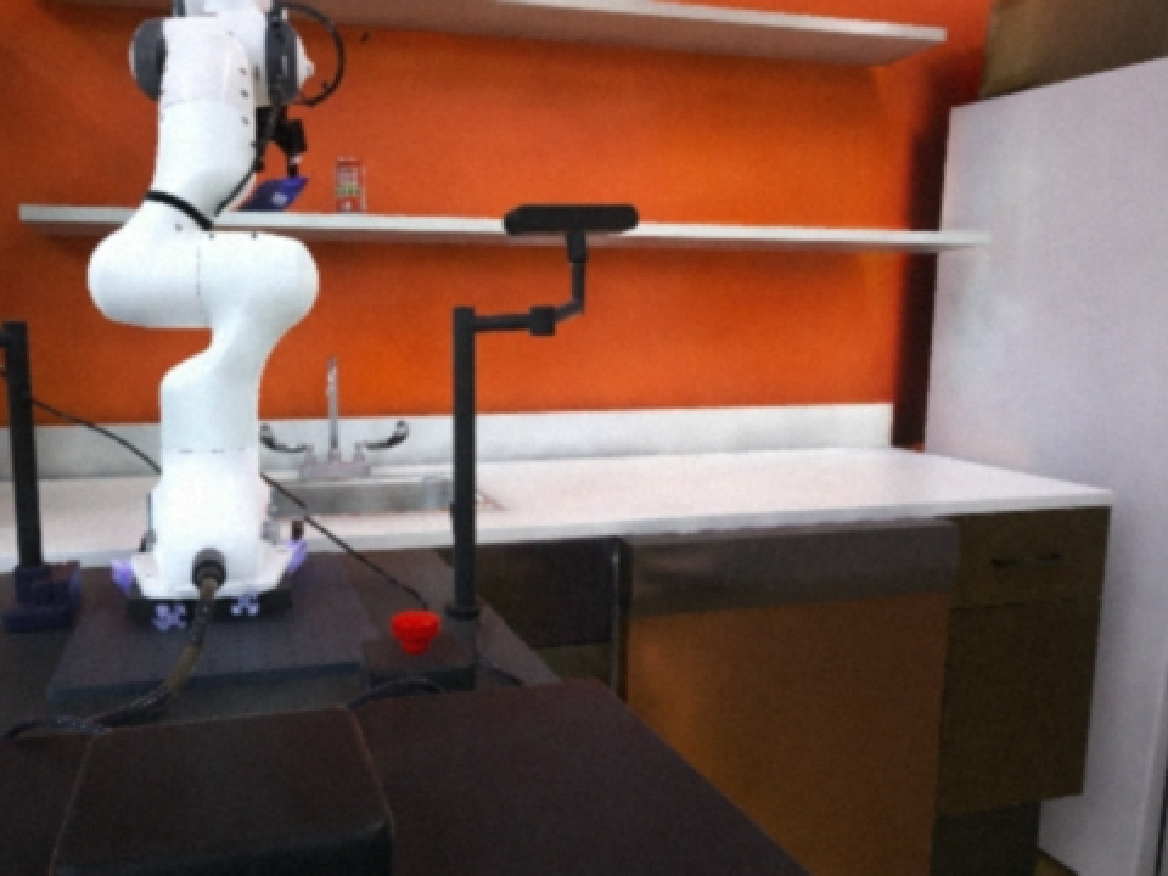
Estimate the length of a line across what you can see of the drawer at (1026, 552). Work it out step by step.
Physical size ≈ 17.8 cm
Edge pixels: (1023, 511), (1031, 603)
Apparent size = √((1031 - 1023)² + (603 - 511)²) = 92 px
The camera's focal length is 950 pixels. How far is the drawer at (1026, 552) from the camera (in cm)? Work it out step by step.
Distance = focal length × physical size / apparent size = 950 × 17.8 / 92 = 183.8 cm
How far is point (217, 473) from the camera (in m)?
1.07
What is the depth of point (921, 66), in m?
2.24
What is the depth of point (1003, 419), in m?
2.14
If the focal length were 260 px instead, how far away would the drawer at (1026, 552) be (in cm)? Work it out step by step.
Distance = focal length × physical size / apparent size = 260 × 17.8 / 92 = 50.3 cm
